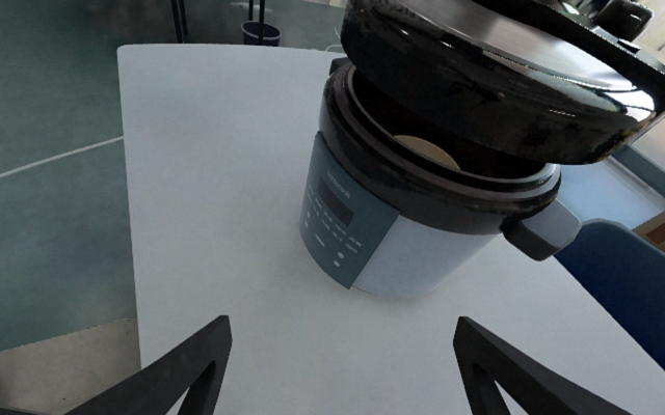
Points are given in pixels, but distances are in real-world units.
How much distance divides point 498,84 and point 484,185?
8.7 cm

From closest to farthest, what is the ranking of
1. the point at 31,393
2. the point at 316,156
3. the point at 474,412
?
the point at 474,412, the point at 316,156, the point at 31,393

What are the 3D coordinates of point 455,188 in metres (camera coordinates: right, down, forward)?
(0.092, -0.014, 0.216)

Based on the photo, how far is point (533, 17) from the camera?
0.611 ft

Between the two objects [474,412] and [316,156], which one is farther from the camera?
[316,156]

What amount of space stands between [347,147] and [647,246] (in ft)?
2.60

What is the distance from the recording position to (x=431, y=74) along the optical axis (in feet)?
0.55

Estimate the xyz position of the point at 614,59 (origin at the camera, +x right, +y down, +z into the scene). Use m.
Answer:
(0.181, -0.095, 0.184)

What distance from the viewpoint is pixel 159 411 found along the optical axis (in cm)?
6.6

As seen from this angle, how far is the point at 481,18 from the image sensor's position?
182mm

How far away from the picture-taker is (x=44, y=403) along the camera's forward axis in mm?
604

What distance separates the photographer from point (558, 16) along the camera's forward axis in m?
0.18

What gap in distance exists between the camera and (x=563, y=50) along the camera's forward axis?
0.18 meters

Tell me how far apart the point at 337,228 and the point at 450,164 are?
0.21 metres

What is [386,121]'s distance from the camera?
0.42m

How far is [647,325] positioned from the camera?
2.079ft

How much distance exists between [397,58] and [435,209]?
112 mm

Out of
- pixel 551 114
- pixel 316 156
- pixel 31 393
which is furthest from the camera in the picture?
pixel 31 393

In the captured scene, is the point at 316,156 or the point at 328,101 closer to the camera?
the point at 328,101

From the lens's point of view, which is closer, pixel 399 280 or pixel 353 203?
pixel 353 203

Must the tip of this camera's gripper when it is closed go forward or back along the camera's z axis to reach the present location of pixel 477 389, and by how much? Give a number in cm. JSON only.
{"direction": "back", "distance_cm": 1.8}

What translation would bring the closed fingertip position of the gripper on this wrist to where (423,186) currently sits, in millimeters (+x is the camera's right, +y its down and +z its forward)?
(65, -61, 110)

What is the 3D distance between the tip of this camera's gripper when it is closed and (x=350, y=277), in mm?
232

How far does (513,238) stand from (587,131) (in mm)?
107

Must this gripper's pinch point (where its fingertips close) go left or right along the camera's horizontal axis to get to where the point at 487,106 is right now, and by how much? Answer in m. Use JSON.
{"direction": "right", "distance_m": 0.084}

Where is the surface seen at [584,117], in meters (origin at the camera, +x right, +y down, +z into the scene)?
(0.139, -0.050, 0.158)

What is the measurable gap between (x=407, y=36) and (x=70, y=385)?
3.012 ft
